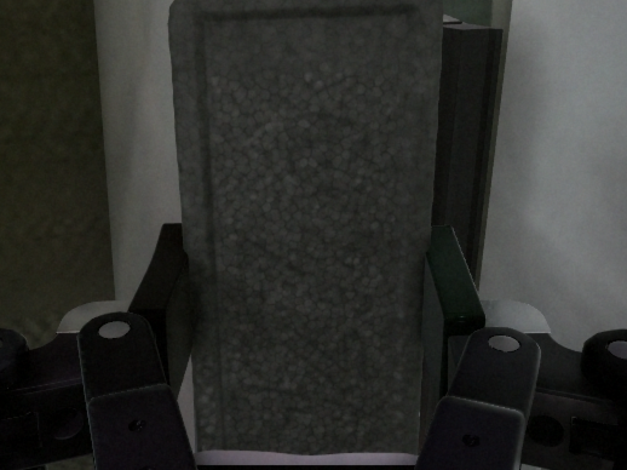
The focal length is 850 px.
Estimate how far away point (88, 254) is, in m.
1.184
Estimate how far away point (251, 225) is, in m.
0.164
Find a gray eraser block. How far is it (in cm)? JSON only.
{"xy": [332, 168], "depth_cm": 16.0}
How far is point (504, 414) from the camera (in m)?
0.114
